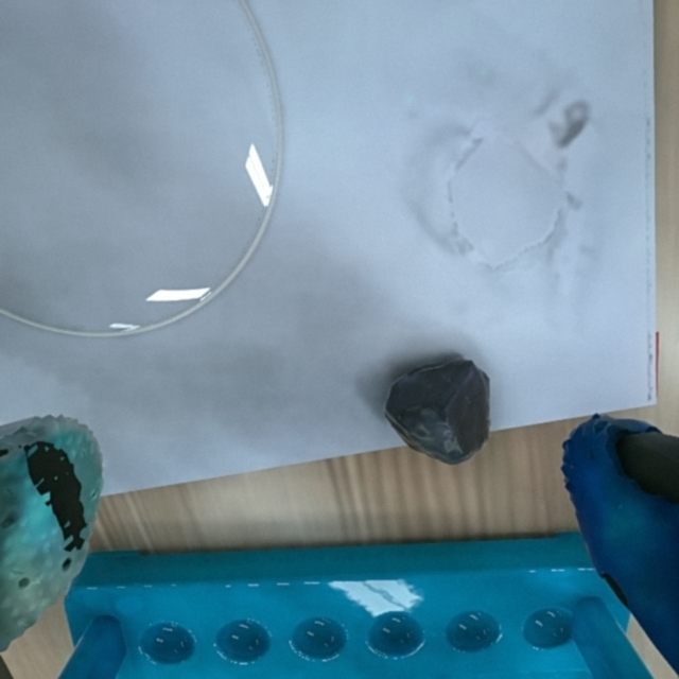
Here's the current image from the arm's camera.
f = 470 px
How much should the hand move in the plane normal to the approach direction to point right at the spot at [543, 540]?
To center the spot at [543, 540] on the tool axis, the gripper moves 6.0 centimetres to the right and 6.6 centimetres down.

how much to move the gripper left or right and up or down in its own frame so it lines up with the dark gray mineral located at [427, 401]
Move the gripper 2.1 centimetres to the right and 1.4 centimetres down.

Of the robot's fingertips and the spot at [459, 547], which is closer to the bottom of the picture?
The spot at [459, 547] is closer to the bottom edge than the robot's fingertips.

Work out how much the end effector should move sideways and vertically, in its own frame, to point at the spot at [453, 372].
Aligning the claw with the spot at [453, 372] in the end effector's frame takes 2.8 centimetres to the right and 1.1 centimetres down.

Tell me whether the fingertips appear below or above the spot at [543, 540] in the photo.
The fingertips appear above the spot at [543, 540] in the photo.

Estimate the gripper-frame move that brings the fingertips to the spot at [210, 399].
The fingertips will meet the spot at [210, 399] after a gripper-frame move of 3.4 centimetres to the left, 2.3 centimetres down and 3.6 centimetres forward.

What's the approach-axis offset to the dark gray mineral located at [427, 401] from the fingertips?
About 2.3 centimetres, forward only.

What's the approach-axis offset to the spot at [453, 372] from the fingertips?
Still 3.1 centimetres.

